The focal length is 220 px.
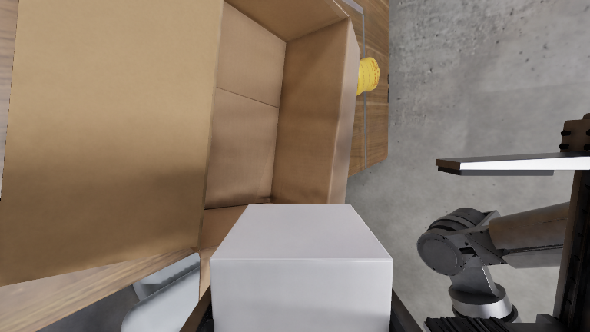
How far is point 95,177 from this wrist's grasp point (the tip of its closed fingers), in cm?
13.8

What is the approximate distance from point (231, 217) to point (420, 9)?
36.42 inches

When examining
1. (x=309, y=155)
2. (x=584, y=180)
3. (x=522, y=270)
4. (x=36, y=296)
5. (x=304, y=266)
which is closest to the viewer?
(x=304, y=266)

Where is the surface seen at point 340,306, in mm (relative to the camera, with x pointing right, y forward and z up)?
(16, 79, -50)

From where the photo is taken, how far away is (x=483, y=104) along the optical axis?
703mm

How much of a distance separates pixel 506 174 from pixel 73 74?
0.24 meters

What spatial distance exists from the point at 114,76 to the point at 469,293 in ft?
1.94

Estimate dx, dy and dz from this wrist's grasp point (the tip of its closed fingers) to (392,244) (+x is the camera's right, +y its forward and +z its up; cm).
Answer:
(43.5, 87.2, -28.7)

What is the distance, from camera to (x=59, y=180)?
4.96 inches

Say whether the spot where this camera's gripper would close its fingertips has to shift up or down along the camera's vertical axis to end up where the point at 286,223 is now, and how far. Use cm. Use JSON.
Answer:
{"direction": "up", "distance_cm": 3.2}

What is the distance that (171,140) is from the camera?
16.2 centimetres

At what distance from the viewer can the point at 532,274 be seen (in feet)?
2.31

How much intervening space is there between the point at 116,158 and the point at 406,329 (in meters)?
0.18

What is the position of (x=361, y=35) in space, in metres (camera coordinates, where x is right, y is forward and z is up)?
(0.200, 0.663, 0.391)

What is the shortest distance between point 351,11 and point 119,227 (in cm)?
71.0

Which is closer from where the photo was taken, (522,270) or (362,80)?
(362,80)

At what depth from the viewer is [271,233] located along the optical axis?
98mm

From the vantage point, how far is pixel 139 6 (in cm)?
14.5

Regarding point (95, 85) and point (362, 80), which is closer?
point (95, 85)

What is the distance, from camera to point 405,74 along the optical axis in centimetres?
82.8

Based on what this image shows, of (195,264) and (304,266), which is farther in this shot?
(195,264)

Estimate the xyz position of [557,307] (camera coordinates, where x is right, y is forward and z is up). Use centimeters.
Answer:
(18.0, 15.1, -9.7)

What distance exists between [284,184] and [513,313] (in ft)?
1.49

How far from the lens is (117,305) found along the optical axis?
0.62 metres

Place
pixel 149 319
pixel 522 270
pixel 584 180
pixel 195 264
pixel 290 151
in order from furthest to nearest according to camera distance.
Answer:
pixel 522 270
pixel 195 264
pixel 149 319
pixel 290 151
pixel 584 180

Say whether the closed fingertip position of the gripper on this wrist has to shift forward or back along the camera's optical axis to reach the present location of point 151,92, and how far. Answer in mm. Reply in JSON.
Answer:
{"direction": "forward", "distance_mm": 40}

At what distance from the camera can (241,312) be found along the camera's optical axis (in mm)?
80
